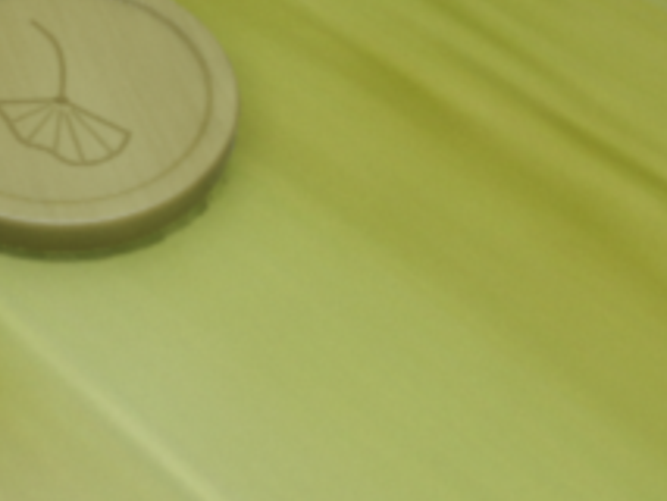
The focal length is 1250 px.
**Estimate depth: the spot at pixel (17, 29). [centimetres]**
I'd say 26.6 cm.

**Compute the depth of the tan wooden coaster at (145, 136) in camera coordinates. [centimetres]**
Approximately 25.4 cm.

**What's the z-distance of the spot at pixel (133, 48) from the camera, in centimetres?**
Looks like 26.9 cm.

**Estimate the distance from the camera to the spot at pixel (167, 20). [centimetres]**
27.5 cm.

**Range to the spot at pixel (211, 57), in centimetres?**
27.0 cm from the camera.

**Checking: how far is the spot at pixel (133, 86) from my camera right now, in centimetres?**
The spot at pixel (133, 86) sits about 26.2 cm away.

